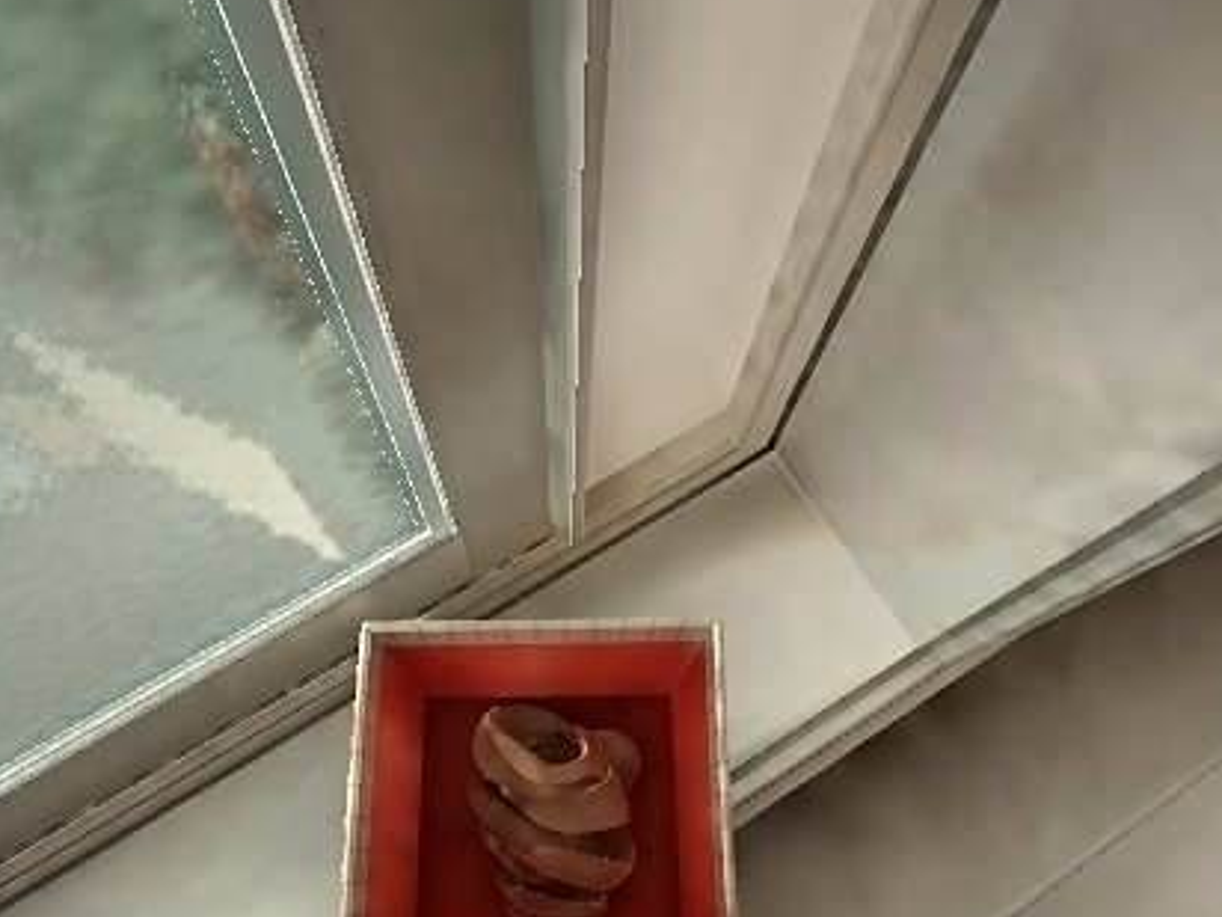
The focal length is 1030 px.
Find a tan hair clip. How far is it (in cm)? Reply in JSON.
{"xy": [562, 770], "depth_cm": 22.7}
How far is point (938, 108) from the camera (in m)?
0.17
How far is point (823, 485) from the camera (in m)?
0.29
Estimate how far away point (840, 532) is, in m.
0.30
